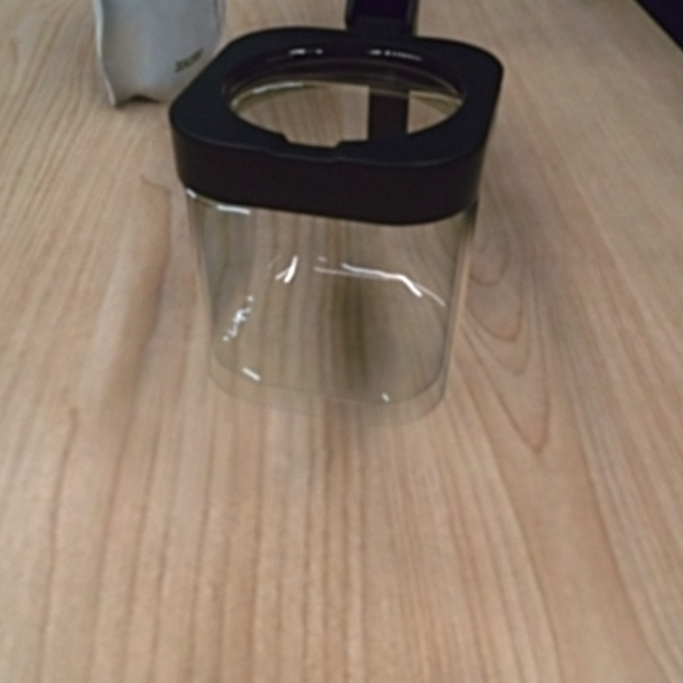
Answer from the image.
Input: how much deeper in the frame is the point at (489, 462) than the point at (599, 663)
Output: 4.4 cm
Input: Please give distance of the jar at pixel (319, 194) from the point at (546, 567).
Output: 10.1 cm
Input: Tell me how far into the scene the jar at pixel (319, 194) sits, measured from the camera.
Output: 17.2 cm
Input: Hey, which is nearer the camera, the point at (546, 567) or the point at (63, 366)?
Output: the point at (546, 567)
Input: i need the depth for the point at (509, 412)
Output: 22.4 cm
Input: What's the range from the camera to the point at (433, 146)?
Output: 17.0 cm
